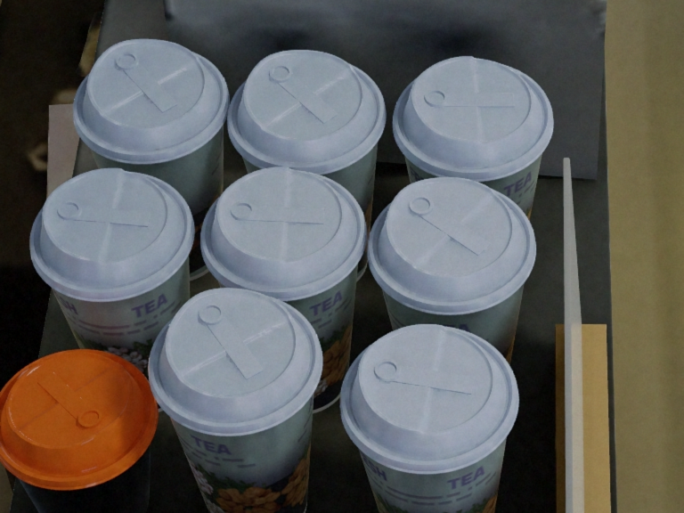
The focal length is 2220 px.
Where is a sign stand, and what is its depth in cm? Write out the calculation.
Location: (577, 360)
Edges: (555, 335), (606, 335)
Size in pixels = 606 - 555 = 51 px
Real size ≈ 3.0 cm
Distance = focal length · real size / size in pixels = 2220 · 3.0 / 51 = 130.6 cm
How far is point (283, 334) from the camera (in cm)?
117.8
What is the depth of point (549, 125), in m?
1.28
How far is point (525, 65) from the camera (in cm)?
135.9
